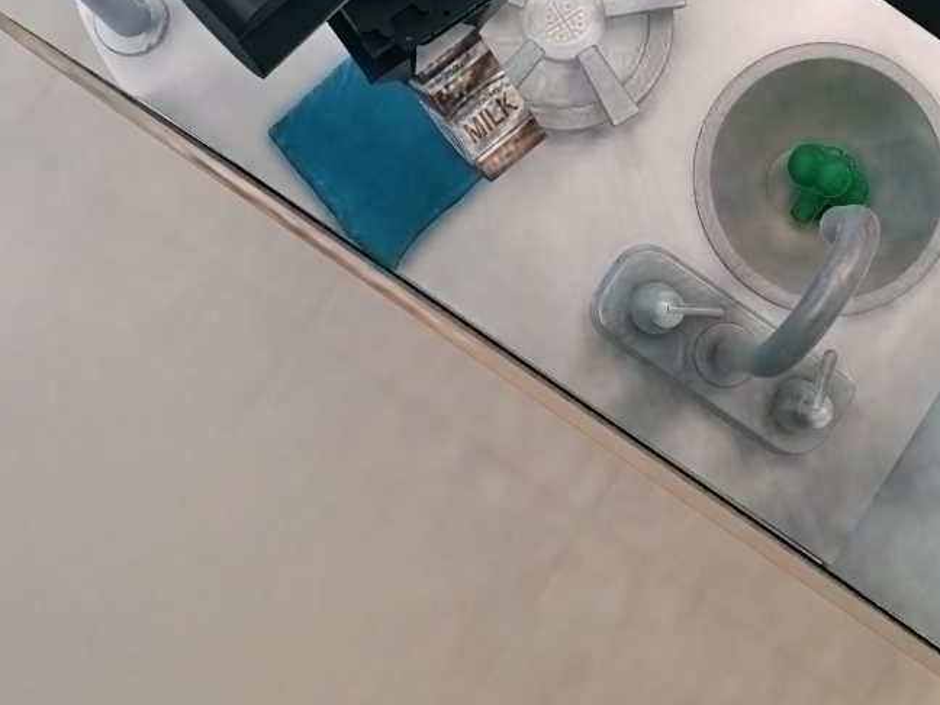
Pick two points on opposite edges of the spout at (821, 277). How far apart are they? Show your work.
Real size ≈ 10.6 cm
Opposite edges: (741, 374), (874, 214)
Size in pixels = √((874 - 741)² + (374 - 214)²) = 208 px
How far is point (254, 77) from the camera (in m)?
0.808
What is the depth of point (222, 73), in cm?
80.6
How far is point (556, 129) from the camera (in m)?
0.815
